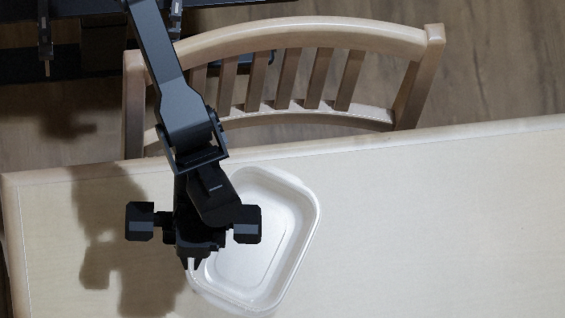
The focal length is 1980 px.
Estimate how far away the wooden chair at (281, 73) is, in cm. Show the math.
True size: about 36.5 cm
Edge pixels: (190, 72), (434, 75)
Size in the image = sqrt((434 - 190)^2 + (75 - 72)^2) = 244 px
Depth = focal length * true size / size in the image = 1980 * 36.5 / 244 = 296.2 cm
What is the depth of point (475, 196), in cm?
290.9
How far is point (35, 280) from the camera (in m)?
2.864
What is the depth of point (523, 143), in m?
2.925
